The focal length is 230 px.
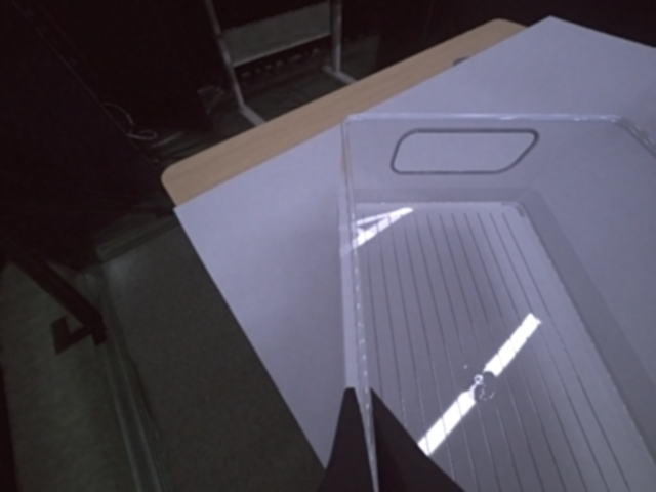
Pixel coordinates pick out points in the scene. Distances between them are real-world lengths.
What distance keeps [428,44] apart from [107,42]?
5.216ft

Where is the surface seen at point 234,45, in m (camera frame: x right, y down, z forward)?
(-0.508, -1.086, 1.221)

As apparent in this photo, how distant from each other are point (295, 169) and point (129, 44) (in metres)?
1.393

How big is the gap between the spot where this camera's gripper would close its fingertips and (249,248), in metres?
0.167

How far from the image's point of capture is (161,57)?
1031mm

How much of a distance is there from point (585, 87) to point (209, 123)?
148.3cm

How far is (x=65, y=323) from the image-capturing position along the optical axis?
0.821 metres

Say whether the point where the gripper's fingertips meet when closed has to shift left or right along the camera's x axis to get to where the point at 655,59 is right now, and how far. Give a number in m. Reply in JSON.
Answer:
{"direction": "right", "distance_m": 0.544}

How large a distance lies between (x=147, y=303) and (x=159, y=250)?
23.2 centimetres

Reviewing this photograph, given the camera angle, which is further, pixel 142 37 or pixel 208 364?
pixel 142 37

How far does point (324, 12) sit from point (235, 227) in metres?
1.834

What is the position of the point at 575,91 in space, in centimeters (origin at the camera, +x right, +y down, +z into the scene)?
(37.1, -23.1, 33.7)

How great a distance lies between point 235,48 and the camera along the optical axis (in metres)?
1.232

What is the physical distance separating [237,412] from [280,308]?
28.35 inches

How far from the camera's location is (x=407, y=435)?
5.1 cm

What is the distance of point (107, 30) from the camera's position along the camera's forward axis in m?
0.975

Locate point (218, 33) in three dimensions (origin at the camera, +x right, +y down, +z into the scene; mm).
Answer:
(-542, -1055, 1117)

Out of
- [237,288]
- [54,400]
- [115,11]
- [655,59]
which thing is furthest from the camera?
[115,11]

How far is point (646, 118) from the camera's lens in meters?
0.304

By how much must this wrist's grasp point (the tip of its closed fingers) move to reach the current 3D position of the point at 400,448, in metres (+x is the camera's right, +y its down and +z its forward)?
(0.005, -0.013, -0.031)

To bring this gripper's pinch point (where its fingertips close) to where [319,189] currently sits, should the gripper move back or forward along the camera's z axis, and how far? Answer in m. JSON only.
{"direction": "forward", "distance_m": 0.169}

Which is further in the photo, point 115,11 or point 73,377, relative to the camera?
point 115,11

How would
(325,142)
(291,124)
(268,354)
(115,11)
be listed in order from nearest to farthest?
1. (268,354)
2. (325,142)
3. (291,124)
4. (115,11)

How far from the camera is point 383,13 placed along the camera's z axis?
1348 mm

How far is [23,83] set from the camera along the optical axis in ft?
2.094

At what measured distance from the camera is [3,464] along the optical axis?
24.22 inches

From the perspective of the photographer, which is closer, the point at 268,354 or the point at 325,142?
the point at 268,354
